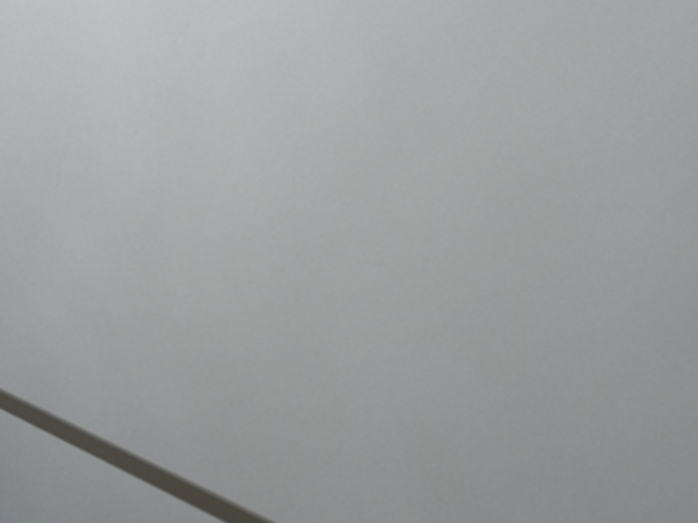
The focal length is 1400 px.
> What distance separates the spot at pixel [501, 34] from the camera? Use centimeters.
approximately 20.1cm
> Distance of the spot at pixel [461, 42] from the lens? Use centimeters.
approximately 20.7cm
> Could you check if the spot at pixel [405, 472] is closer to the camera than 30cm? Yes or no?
yes
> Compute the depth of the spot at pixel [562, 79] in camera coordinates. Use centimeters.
approximately 19.6cm
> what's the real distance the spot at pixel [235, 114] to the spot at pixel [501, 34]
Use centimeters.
approximately 6.0cm
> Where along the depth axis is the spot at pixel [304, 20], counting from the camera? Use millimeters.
approximately 228mm
